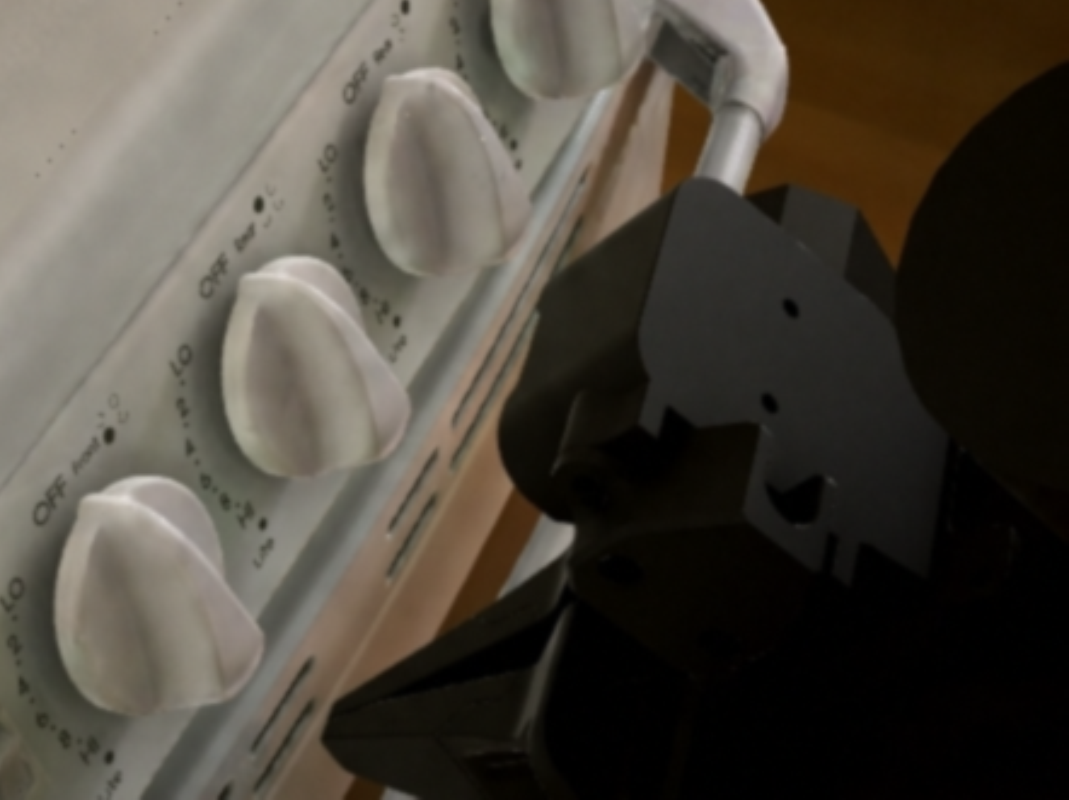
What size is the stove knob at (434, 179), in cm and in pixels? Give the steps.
Physical size ≈ 5.2 cm
Edges: (388, 77), (475, 267)
Size in the image = sqrt((475 - 388)^2 + (267 - 77)^2) = 209 px
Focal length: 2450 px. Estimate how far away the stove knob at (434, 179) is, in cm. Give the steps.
Depth = focal length * physical size / size in the image = 2450 * 5.2 / 209 = 61.0 cm
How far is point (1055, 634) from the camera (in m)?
0.340
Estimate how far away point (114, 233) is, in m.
0.524
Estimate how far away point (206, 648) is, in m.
0.510
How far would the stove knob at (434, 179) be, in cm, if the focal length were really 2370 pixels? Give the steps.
Depth = focal length * physical size / size in the image = 2370 * 5.2 / 209 = 59.0 cm
